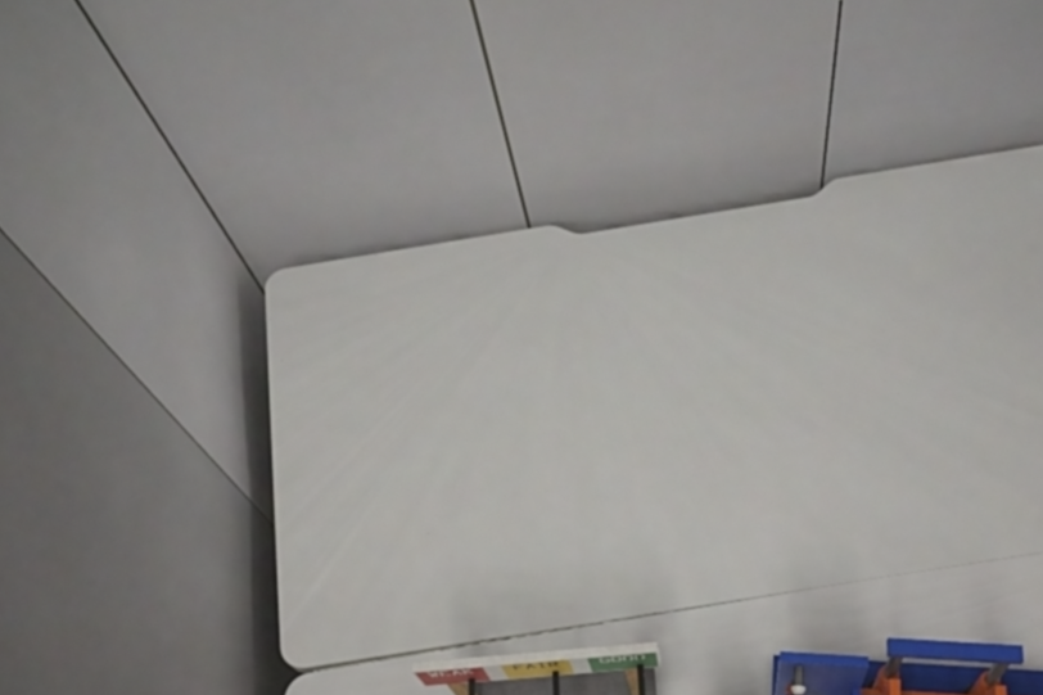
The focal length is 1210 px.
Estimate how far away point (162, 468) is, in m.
1.26
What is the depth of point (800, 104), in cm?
154.3
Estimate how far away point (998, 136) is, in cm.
165.2
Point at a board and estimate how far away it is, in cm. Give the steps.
Location: (595, 687)
Edges: (452, 692), (654, 675)
Size in the image = √((654 - 452)² + (692 - 675)²) = 203 px
Physical size ≈ 22.9 cm
Depth = focal length · physical size / size in the image = 1210 · 22.9 / 203 = 136.5 cm
